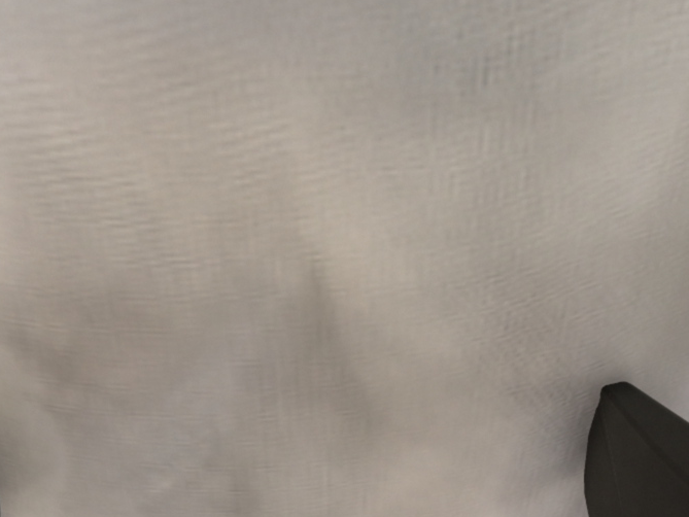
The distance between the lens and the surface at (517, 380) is 10.8 cm.
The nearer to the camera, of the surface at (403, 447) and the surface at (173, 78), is the surface at (173, 78).
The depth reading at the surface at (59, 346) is 10.0 cm.
